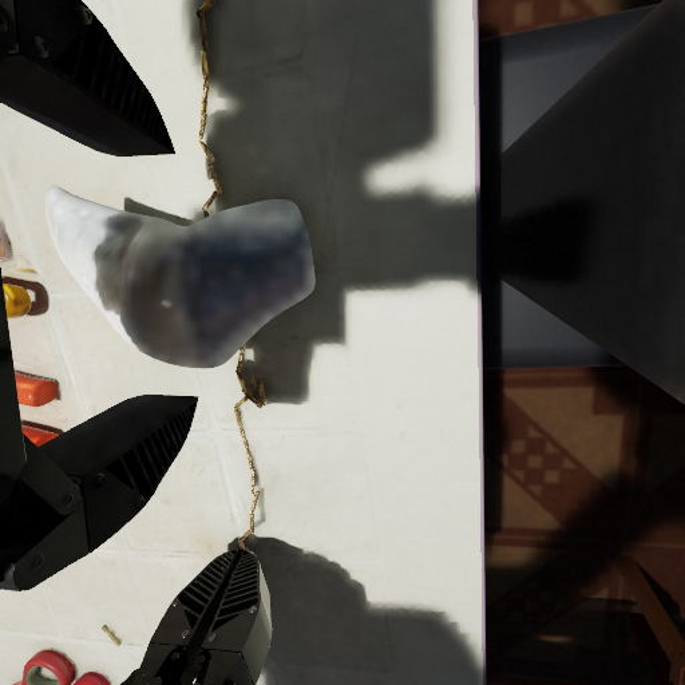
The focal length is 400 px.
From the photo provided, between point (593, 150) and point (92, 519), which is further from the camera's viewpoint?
point (593, 150)

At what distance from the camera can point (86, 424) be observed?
134 mm

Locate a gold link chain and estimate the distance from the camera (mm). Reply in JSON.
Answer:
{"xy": [204, 103], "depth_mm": 191}

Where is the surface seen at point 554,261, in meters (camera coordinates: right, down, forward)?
(0.157, -0.060, 0.295)

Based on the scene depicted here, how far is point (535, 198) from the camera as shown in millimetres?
337

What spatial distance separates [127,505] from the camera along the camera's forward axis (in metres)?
0.120

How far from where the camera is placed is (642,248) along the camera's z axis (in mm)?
174

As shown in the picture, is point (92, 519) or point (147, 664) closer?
point (92, 519)

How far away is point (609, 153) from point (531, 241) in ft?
0.521

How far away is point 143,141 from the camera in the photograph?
13.5cm

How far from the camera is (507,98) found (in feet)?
1.715

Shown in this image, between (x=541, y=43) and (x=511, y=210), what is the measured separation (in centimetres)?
25.5

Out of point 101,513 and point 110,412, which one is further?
point 110,412

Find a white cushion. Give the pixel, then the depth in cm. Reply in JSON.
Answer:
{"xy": [122, 258], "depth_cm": 14.8}

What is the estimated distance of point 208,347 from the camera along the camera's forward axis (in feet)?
0.528

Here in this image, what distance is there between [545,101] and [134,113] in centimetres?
56.4

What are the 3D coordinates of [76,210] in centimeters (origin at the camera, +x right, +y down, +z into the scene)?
(-11.1, -5.5, 16.7)

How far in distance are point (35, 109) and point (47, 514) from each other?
11.1 cm

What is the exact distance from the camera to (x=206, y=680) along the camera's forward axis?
181mm
